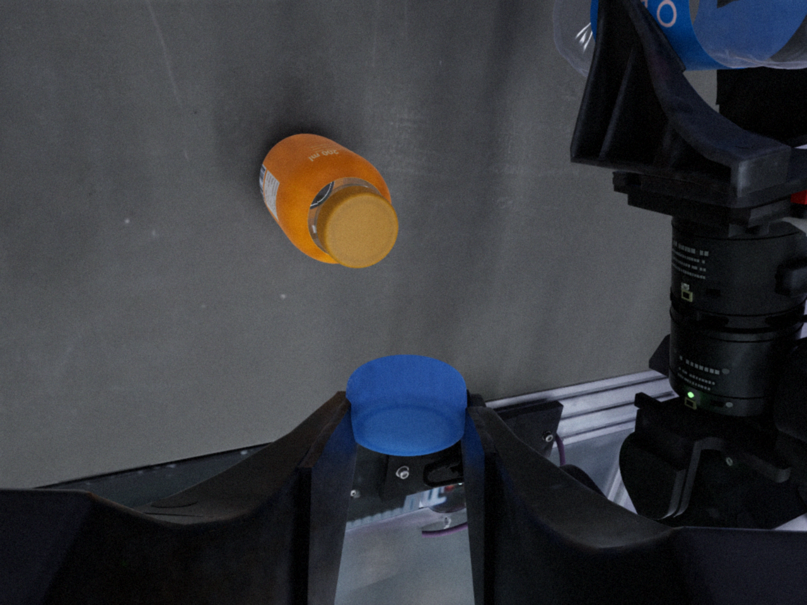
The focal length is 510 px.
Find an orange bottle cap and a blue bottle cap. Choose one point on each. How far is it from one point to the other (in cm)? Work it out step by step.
Orange bottle cap: pixel (354, 211), depth ≈ 24.0 cm
Blue bottle cap: pixel (429, 387), depth ≈ 12.3 cm
Offset in the image plane ≈ 7.0 cm
Depth offset = 24.0 - 12.3 = 11.7 cm
Distance = √(offset in the image plane² + depth offset²) = √(7.0² + 11.7²) = 13.6 cm
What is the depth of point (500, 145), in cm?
39.4
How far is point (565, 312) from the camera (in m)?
0.508
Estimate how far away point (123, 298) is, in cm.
32.6
